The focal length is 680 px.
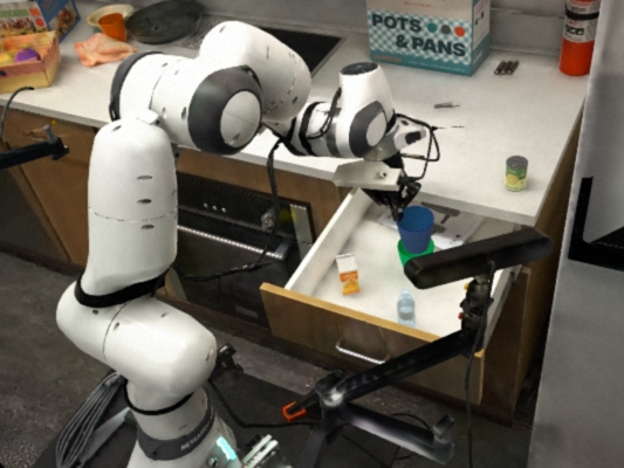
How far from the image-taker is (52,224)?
2.464 metres

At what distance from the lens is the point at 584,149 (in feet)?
3.346

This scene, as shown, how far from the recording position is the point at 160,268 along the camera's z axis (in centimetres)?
86.4

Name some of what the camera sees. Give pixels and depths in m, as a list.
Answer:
- pink cloth (91, 56): 2.081 m
- tied grey cable (91, 400): 1.310 m
- blue cup (413, 240): 1.389 m
- dark shallow round pan (173, 28): 2.174 m

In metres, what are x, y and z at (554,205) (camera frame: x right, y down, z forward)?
(0.568, -0.067, 1.596)

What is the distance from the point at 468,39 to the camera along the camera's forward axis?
166.8cm

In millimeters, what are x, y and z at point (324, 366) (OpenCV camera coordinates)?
(42, 434, 2217)

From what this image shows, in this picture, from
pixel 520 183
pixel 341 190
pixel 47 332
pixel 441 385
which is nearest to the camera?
pixel 441 385

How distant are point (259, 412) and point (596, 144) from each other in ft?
2.416

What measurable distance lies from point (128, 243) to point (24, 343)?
1.878 m

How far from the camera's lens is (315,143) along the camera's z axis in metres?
1.185

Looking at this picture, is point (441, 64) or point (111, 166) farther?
point (441, 64)

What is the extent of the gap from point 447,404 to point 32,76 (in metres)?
1.560

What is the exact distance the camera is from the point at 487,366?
179.4 cm

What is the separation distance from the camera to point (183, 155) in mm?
1802

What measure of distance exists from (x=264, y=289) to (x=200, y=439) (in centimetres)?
37.2

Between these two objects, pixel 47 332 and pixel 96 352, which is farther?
pixel 47 332

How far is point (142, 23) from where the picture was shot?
7.294 ft
